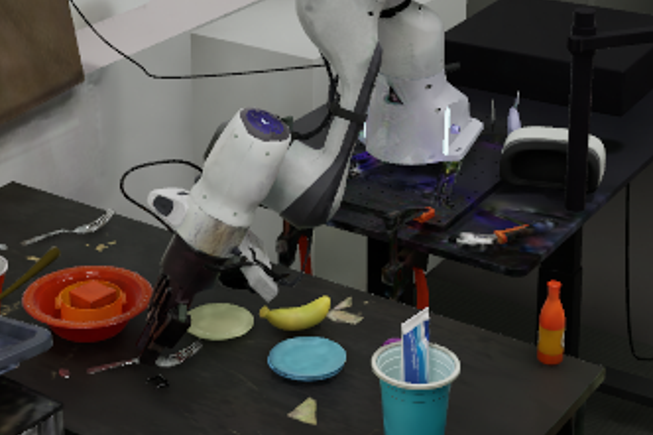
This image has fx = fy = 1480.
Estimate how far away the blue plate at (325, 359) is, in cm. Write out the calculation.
Actual size ~ 9.8 cm
Edge pixels: (269, 357), (345, 357)
Size in pixels = 345 - 269 = 76 px
Depth = focal length * actual size / size in pixels = 1480 * 9.8 / 76 = 190.8 cm
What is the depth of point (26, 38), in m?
2.84
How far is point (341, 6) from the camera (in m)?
1.88
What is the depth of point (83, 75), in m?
2.99
